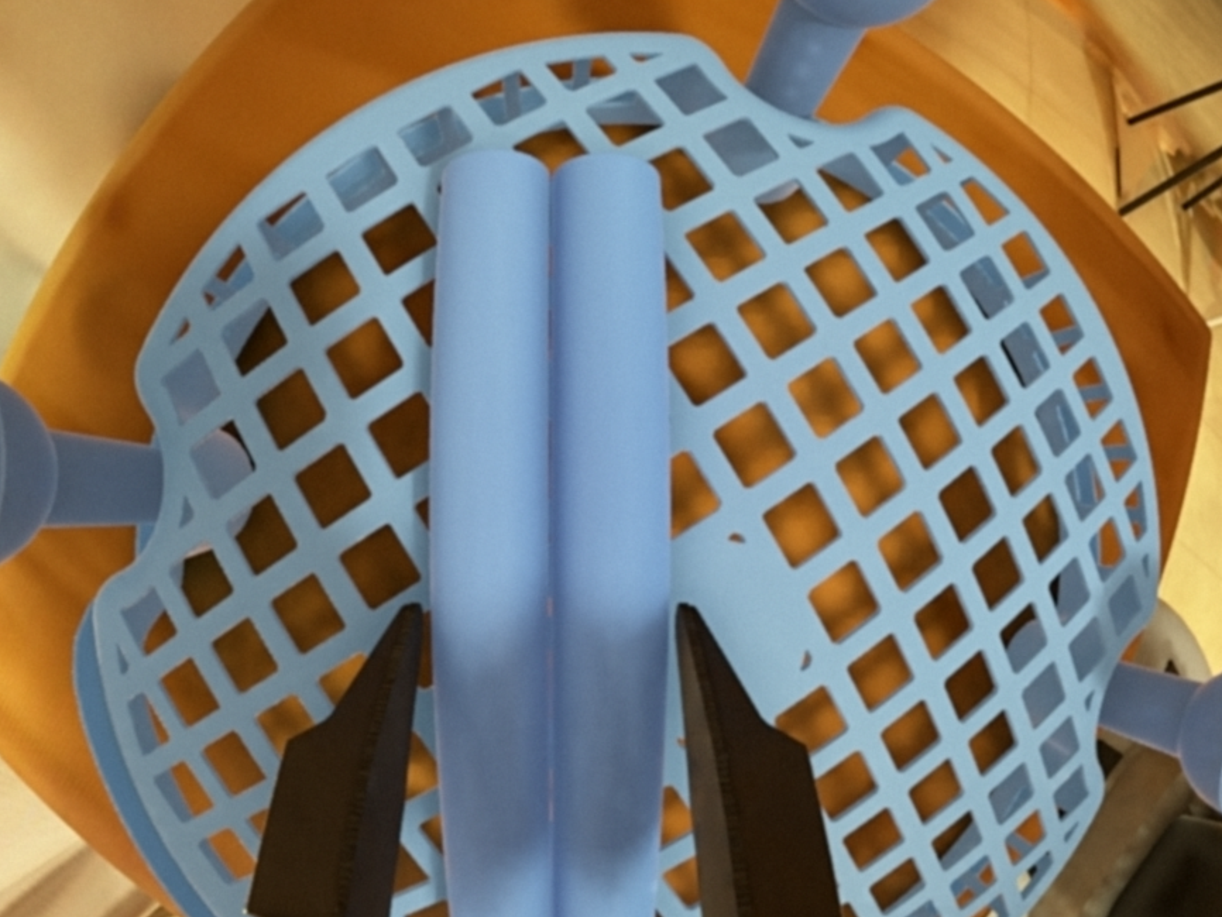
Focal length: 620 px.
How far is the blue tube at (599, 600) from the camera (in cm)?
10.5
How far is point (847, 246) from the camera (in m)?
0.12
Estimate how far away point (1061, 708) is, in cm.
11.9
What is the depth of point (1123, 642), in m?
0.12
